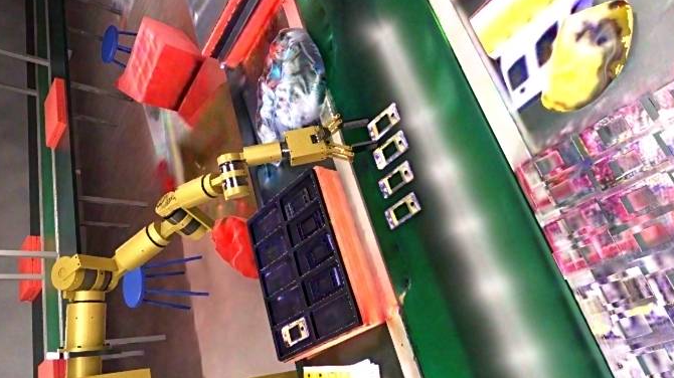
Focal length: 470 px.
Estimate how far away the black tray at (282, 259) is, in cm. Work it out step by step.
Physical span: about 45.7 cm
Edge pixels: (278, 194), (326, 345)
Span in the image = sqrt((326 - 278)^2 + (345 - 194)^2) = 158 px
Distance from the camera = focal length * physical span / span in the image = 470 * 45.7 / 158 = 135.9 cm
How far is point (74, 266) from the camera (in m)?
1.280
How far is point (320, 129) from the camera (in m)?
1.185
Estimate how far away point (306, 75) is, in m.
1.378
